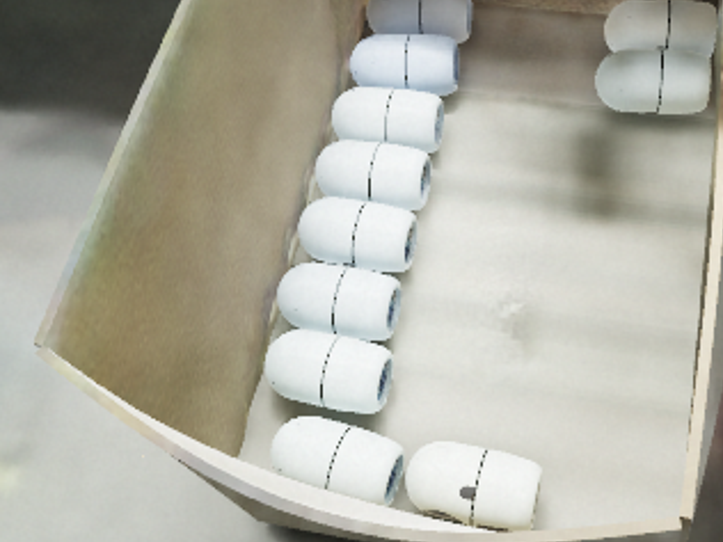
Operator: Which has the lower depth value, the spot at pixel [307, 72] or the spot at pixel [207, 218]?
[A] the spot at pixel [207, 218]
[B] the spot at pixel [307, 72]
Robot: [A]
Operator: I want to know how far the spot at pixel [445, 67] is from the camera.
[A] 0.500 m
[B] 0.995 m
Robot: [B]
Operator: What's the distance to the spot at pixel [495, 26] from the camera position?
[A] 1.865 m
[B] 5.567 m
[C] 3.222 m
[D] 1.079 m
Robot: [D]
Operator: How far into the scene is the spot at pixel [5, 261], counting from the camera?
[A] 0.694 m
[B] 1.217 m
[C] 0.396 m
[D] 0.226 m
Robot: [B]
